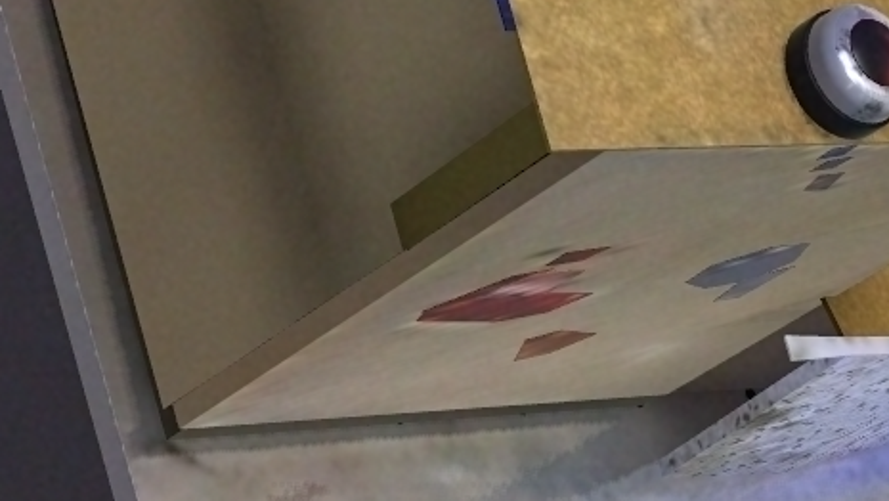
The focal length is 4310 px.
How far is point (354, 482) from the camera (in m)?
2.561
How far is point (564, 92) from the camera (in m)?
2.186
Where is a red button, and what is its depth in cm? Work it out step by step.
Pixel: (865, 106)
Endpoints: (814, 14), (887, 123)
Size in the image = √((887 − 814)² + (123 − 14)²) = 131 px
Physical size ≈ 7.0 cm
Distance from the camera = focal length × physical size ÷ size in the image = 4310 × 7.0 ÷ 131 = 230.3 cm
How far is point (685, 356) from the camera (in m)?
2.639
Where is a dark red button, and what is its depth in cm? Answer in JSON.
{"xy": [884, 67], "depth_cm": 228.5}
